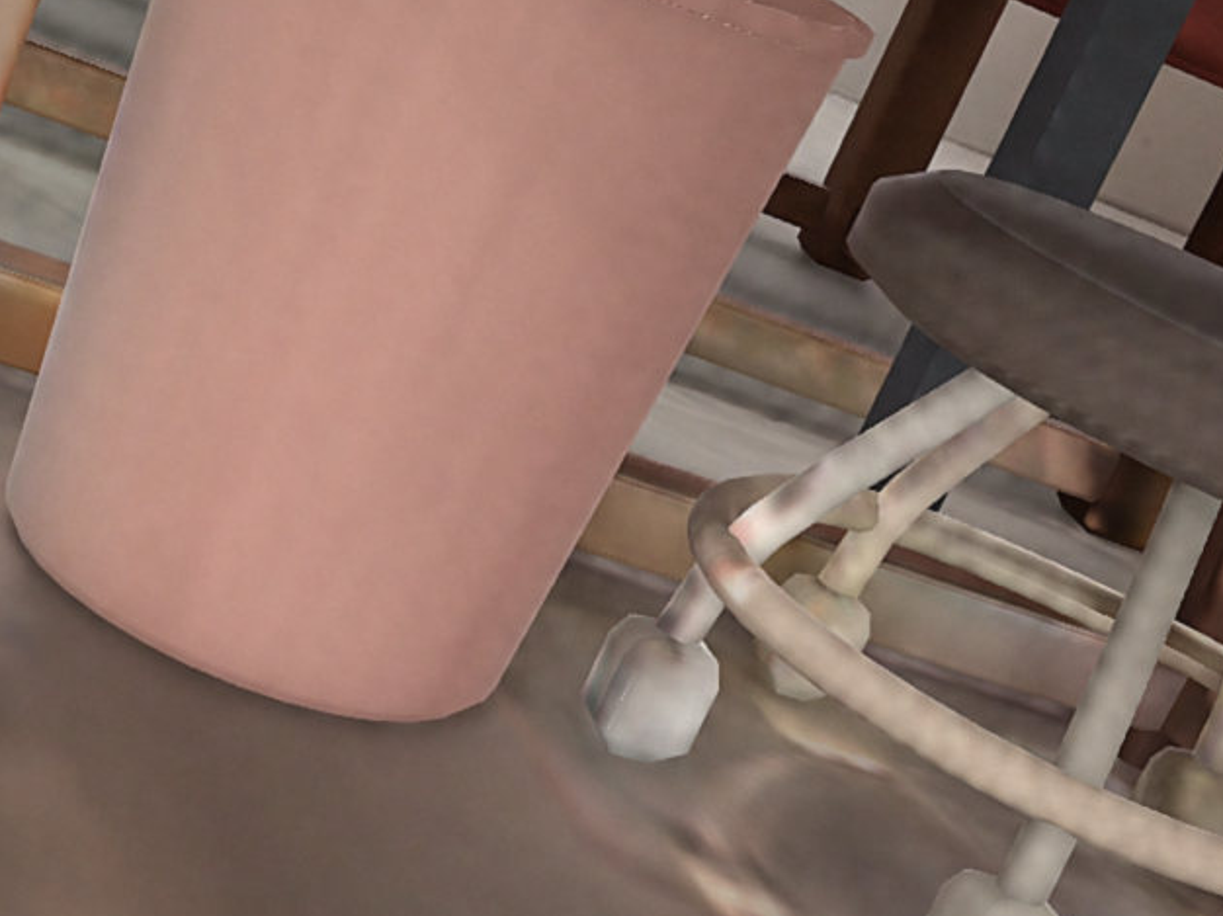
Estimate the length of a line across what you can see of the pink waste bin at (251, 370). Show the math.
True size ≈ 20.8 cm
Opposite edges: (111, 131), (654, 403)
Size in the image = √((654 - 111)² + (403 - 131)²) = 607 px
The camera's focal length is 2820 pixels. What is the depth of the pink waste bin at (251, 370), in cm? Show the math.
Depth = focal length × true size / size in the image = 2820 × 20.8 / 607 = 96.6 cm
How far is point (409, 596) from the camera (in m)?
0.960
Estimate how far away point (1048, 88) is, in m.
1.421
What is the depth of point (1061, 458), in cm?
173.9
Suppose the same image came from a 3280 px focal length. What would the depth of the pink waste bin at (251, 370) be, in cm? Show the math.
Depth = focal length × true size / size in the image = 3280 × 20.8 / 607 = 112.4 cm
